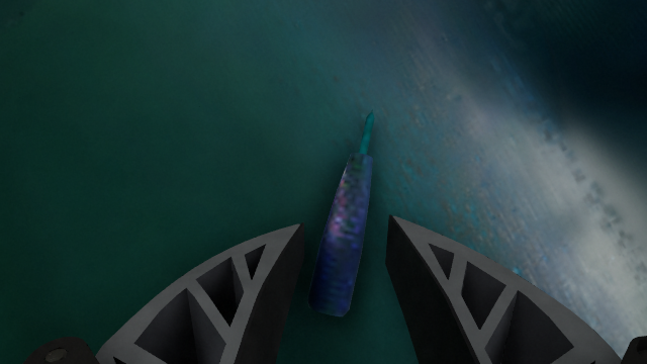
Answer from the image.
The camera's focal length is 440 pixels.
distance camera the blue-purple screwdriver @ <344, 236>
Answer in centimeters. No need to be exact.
12
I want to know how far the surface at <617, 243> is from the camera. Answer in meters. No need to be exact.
0.13
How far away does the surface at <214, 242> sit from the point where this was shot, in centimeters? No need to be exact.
13
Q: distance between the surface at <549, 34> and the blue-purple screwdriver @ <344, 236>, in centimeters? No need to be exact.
9
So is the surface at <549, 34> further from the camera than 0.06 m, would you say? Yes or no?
Yes
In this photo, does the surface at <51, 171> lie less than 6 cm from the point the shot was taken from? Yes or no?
No
